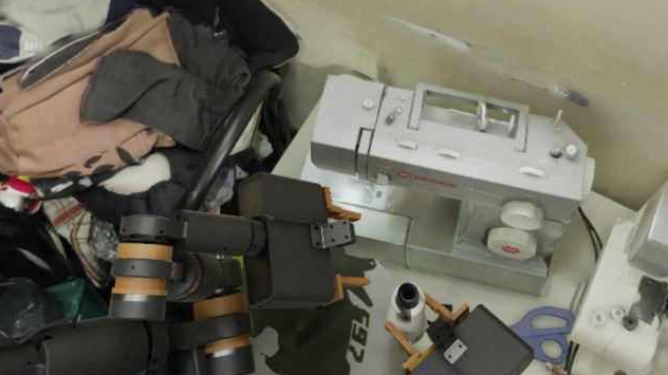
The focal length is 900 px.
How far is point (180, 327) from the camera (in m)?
1.088
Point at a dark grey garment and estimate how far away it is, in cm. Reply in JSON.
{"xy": [148, 102], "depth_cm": 145.8}
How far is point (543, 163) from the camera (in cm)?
120.2
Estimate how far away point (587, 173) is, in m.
1.235
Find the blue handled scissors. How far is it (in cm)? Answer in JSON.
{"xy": [534, 333], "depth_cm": 137.0}
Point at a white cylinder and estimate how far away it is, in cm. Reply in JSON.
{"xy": [415, 326], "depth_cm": 113.8}
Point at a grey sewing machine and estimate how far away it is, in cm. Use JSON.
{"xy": [484, 212], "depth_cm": 127.6}
